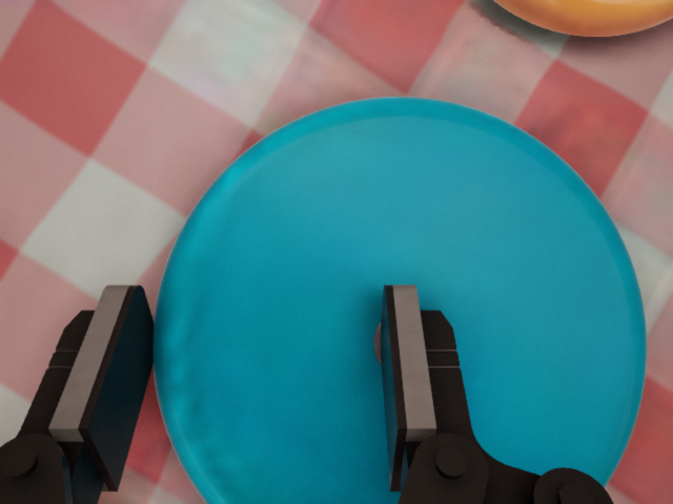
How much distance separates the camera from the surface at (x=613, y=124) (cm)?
16.9
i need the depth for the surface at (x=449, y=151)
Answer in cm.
14.7
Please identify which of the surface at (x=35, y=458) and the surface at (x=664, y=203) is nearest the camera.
surface at (x=35, y=458)
